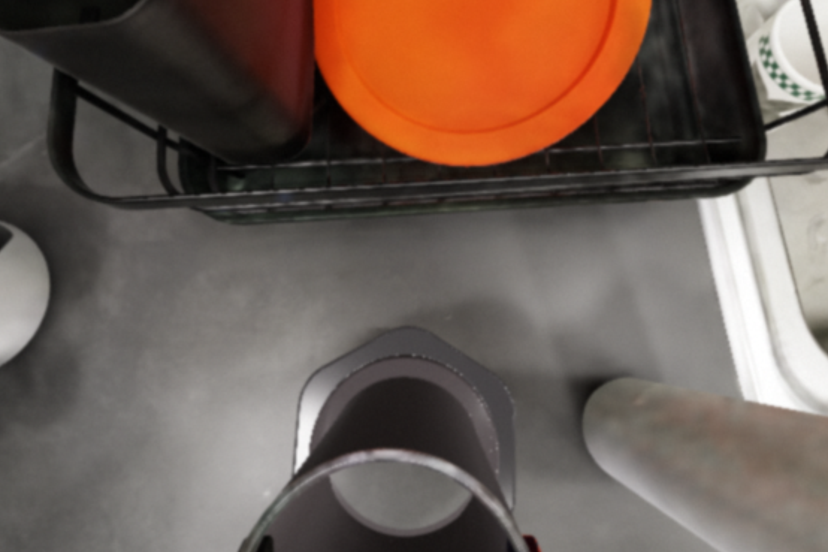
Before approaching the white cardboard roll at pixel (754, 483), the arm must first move 10 cm right and 1 cm up.
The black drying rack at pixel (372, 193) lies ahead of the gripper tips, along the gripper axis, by 4 cm.
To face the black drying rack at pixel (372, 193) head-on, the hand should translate 1 cm left and 9 cm up.
